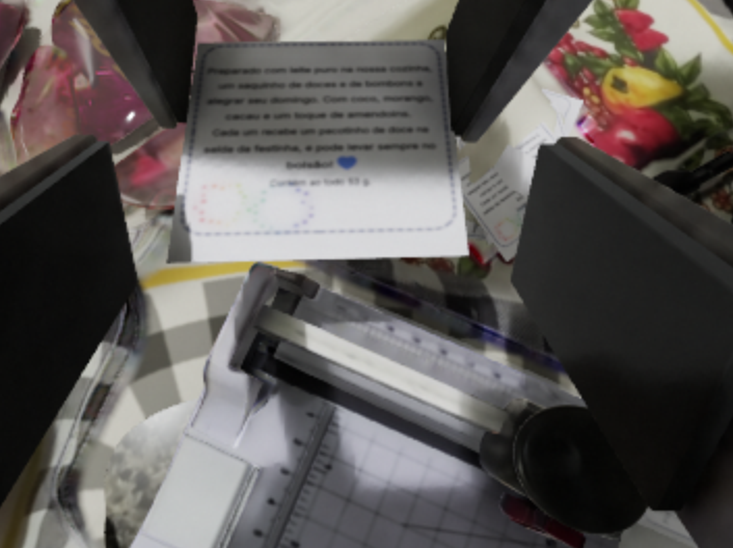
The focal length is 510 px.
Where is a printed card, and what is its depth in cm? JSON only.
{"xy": [374, 111], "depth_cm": 11.8}
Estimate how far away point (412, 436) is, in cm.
17.4
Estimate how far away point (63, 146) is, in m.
0.08
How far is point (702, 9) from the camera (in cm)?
29.7
